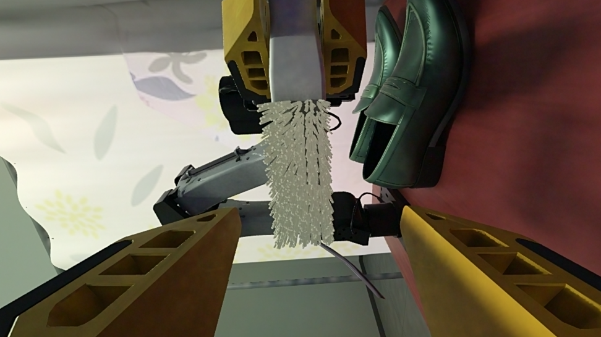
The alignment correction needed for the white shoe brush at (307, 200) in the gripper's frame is 6 mm to the left and 13 mm down.
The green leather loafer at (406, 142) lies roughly 220 mm from the fingertips.
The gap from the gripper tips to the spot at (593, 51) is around 199 mm.
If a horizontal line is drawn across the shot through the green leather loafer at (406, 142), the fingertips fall below it.
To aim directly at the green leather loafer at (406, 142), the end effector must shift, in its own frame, down.
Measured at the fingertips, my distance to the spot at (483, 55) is 244 mm.
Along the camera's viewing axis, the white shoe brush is 121 mm out.
